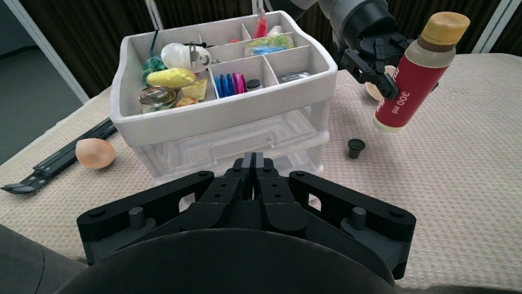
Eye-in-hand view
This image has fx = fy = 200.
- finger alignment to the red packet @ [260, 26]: Right 0.5 cm, up 13.4 cm.
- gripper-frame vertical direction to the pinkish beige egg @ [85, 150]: Down.
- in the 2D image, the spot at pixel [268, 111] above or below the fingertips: Above.
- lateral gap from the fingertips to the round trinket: Left 9.2 cm.
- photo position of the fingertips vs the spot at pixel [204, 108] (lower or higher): Lower.
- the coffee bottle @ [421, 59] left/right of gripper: Right.
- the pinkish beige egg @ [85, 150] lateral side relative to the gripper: Left.
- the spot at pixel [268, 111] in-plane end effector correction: Right 1.3 cm, up 3.7 cm.
